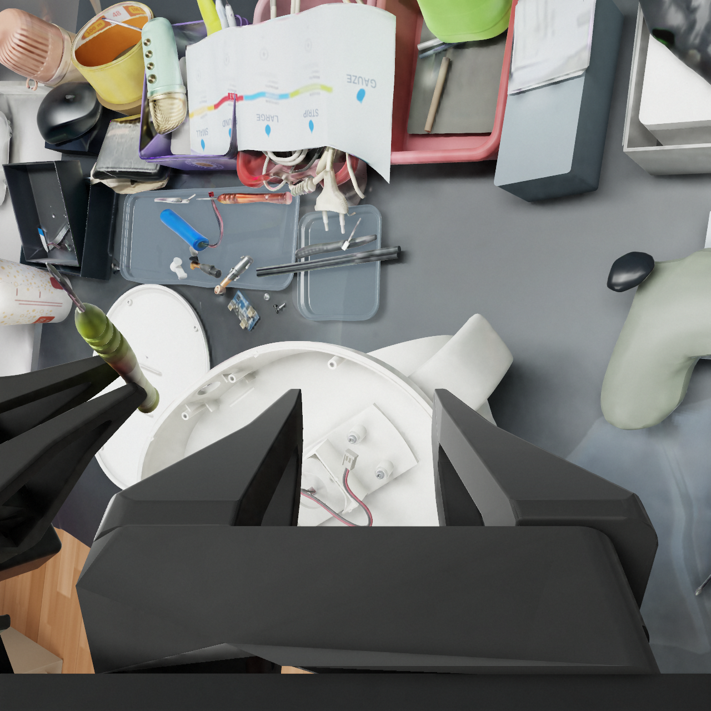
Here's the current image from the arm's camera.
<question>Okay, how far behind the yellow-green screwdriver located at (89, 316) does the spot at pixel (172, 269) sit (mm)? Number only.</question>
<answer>577</answer>
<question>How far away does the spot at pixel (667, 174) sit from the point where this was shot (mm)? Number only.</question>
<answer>516</answer>
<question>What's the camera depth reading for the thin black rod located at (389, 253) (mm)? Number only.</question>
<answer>630</answer>
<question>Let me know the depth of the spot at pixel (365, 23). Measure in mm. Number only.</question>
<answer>578</answer>
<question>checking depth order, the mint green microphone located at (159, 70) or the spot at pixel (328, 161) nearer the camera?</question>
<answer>spot at pixel (328, 161)</answer>
